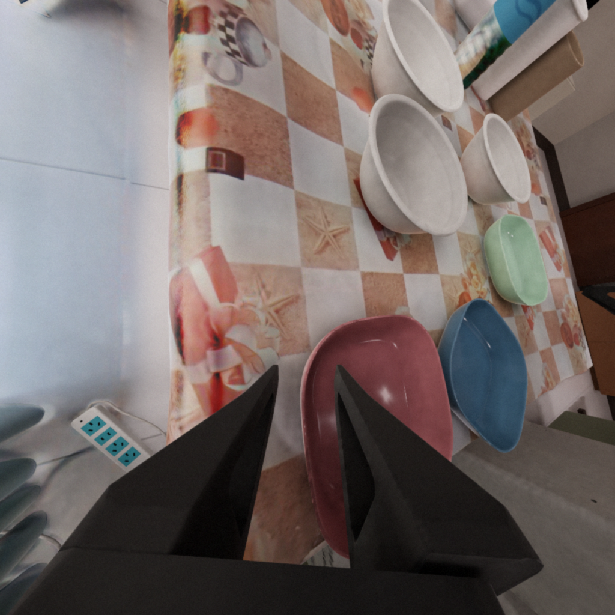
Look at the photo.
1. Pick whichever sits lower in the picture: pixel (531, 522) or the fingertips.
pixel (531, 522)
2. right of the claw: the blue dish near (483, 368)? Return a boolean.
true
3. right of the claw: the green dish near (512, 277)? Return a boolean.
true
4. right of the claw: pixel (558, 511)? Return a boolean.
true
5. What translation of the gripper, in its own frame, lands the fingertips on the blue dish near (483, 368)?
right 22.3 centimetres, down 9.1 centimetres and forward 11.1 centimetres
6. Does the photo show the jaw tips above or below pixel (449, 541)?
above
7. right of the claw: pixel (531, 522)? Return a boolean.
true
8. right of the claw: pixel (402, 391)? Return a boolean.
true
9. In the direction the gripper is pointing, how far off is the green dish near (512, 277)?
24.1 centimetres
